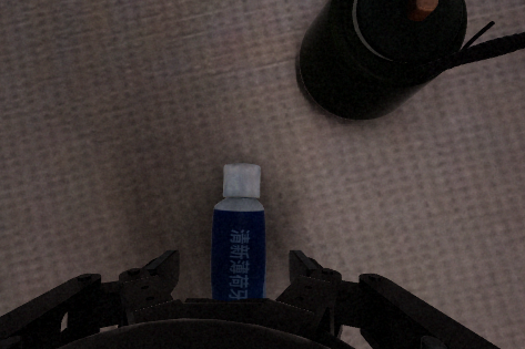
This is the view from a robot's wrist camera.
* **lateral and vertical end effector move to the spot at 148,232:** 2.9 in left, 0.6 in up
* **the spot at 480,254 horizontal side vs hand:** right
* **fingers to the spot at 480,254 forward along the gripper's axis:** 1.3 in
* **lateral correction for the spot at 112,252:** left
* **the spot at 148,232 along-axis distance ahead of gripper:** 1.3 in
